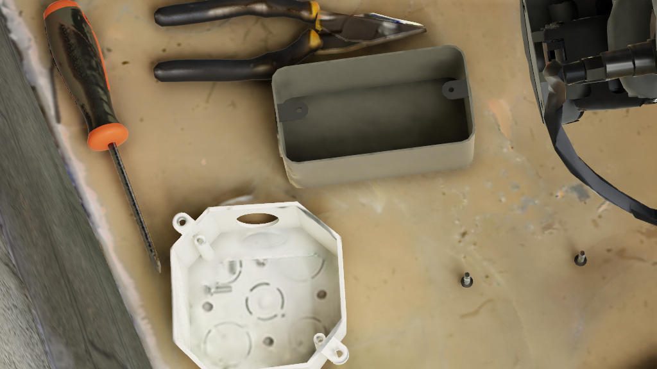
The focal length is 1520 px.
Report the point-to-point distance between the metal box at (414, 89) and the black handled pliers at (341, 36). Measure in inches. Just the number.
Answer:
2.0
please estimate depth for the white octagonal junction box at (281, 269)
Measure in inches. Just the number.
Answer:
32.3
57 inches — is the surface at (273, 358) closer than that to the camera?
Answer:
Yes
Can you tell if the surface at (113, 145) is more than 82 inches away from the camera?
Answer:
No
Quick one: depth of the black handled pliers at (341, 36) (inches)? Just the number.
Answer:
33.7
